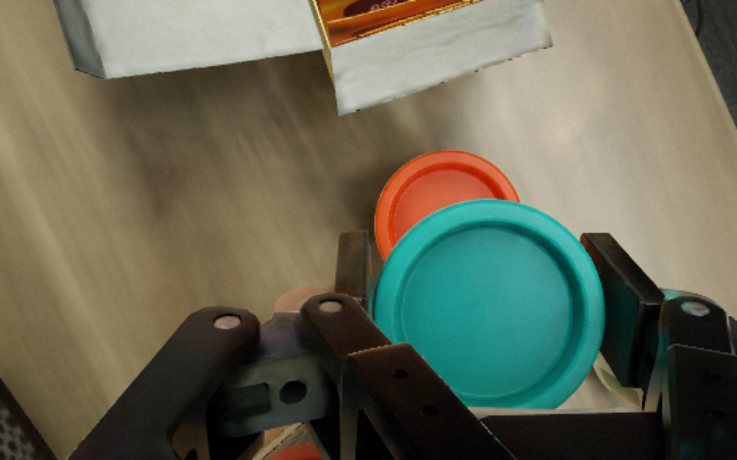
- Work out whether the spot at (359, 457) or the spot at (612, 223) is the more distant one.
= spot at (612, 223)
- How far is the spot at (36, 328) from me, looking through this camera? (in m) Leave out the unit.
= 0.282
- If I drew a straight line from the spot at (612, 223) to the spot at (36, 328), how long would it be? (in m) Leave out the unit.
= 0.251
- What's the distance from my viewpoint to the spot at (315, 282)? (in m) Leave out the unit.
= 0.284
